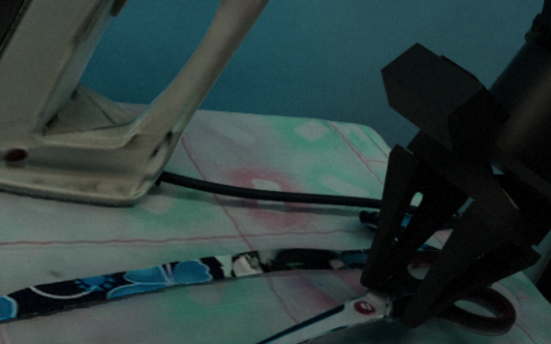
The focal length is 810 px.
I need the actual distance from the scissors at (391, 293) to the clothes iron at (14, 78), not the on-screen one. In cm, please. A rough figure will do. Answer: As the crow flies, the scissors at (391, 293) to the clothes iron at (14, 78) is 23 centimetres.
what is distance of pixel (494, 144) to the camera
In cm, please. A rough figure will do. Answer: By my estimate, pixel (494, 144) is 39 centimetres from the camera.
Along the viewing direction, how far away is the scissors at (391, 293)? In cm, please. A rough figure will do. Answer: The scissors at (391, 293) have a depth from the camera of 44 centimetres.
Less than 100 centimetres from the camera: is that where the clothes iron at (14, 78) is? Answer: yes
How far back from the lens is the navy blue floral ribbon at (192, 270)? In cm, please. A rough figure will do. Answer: The camera is separated from the navy blue floral ribbon at (192, 270) by 45 centimetres.
